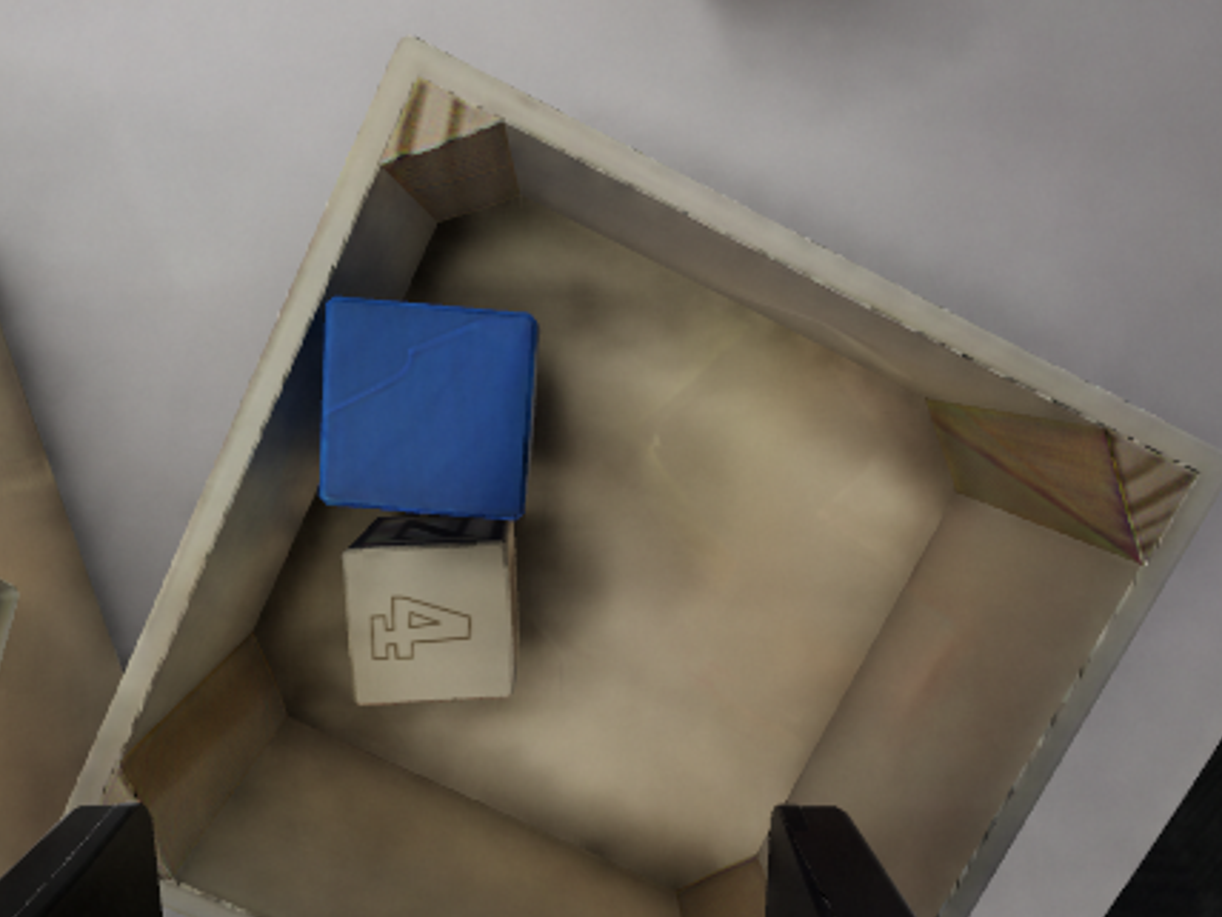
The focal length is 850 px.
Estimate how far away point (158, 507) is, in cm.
18.3
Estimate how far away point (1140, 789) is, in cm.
19.3
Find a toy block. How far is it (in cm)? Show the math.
Location: (415, 635)
Opposite edges: (345, 612), (516, 603)
Size in pixels = sqrt((516 - 345)^2 + (612 - 603)^2) = 171 px
Real size: about 3.0 cm
Distance = focal length * real size / size in pixels = 850 * 3.0 / 171 = 14.9 cm
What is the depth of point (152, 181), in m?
0.174
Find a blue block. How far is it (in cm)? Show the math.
Location: (401, 444)
Opposite edges: (323, 400), (533, 417)
Size in pixels = sqrt((533 - 323)^2 + (417 - 400)^2) = 211 px
Real size: about 2.9 cm
Distance = focal length * real size / size in pixels = 850 * 2.9 / 211 = 11.7 cm
